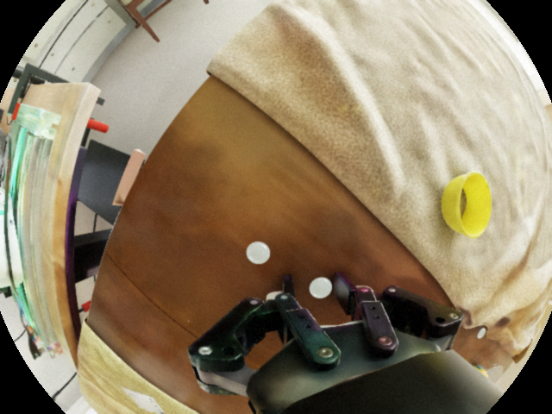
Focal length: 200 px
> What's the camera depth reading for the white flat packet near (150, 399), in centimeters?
17.5
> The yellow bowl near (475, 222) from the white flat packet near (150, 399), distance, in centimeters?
49.7
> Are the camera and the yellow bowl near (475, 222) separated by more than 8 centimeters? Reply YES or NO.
YES
